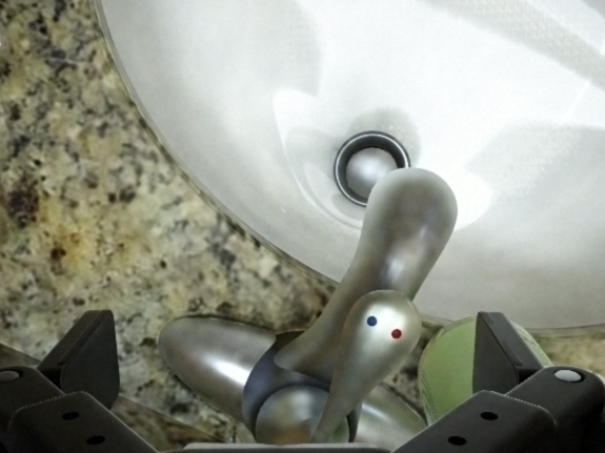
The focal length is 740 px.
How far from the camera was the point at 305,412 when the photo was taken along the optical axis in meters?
0.318

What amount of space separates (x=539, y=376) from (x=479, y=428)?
31 millimetres

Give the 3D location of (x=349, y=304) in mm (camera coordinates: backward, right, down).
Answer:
(-318, 20, 33)

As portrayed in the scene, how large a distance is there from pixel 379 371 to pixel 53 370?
0.156m

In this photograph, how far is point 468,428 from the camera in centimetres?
10.3

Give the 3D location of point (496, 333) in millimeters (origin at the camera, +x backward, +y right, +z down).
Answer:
(-156, 41, 23)

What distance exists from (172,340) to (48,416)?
11.48 inches

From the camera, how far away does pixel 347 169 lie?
0.533 metres

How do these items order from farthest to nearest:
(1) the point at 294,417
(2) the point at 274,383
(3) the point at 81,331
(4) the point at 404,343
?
(2) the point at 274,383 > (1) the point at 294,417 > (4) the point at 404,343 > (3) the point at 81,331

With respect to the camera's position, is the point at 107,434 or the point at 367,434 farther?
the point at 367,434

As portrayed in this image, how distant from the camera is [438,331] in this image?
393 millimetres

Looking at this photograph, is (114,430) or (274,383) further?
(274,383)

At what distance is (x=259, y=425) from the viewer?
0.333m

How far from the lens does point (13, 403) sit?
120 mm

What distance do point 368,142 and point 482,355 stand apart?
0.379 m

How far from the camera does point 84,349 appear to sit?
15.3 centimetres

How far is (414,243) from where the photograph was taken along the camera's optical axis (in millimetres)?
307
